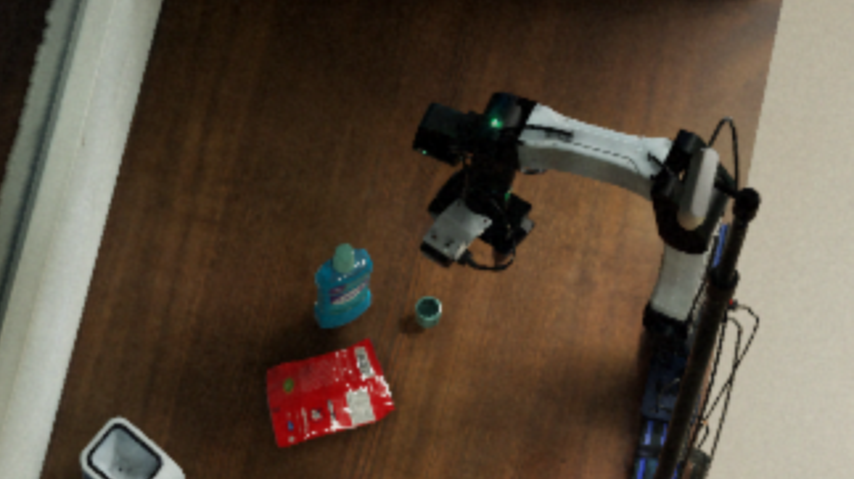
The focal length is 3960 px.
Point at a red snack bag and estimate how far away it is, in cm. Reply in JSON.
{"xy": [355, 379], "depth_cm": 507.4}
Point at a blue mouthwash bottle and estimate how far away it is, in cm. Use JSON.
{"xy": [342, 284], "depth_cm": 501.5}
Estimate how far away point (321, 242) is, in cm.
517.3
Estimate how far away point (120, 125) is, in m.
5.157
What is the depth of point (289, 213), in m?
5.190
